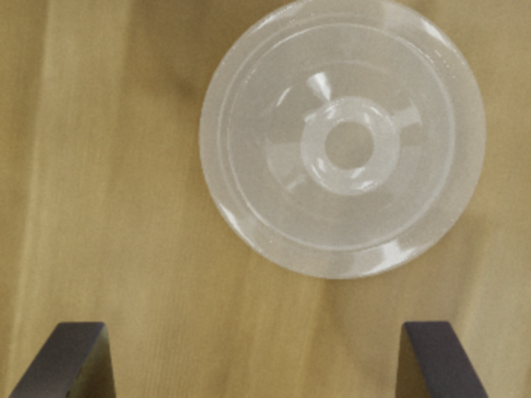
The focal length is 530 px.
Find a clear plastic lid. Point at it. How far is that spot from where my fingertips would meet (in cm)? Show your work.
Where the fingertips would meet: at (255, 372), depth ≈ 8.7 cm
Clear plastic lid: at (339, 87), depth ≈ 15.9 cm
Forward = object depth − fingertip depth = 15.9 − 8.7 = 7.2 cm
Right of the fingertips ≈ 2.2 cm
Down from the fingertips ≈ -5.9 cm
Total distance = √(forward² + right² + down²) = √(7.2² + 2.2² + (-5.9)²) = 9.6 cm
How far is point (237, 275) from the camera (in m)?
0.192
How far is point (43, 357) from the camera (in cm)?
7.3
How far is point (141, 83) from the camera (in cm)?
18.2
